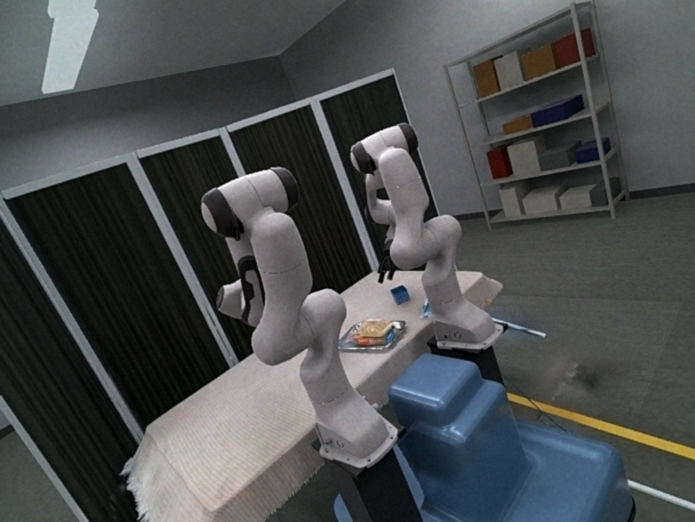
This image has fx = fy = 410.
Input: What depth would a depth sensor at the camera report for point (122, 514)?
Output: about 1.60 meters
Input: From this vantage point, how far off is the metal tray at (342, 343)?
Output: about 1.59 meters
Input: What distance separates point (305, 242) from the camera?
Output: about 2.39 meters
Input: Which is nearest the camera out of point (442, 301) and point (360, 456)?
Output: point (360, 456)
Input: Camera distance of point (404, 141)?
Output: about 1.25 meters
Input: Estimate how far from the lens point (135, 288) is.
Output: about 1.84 meters
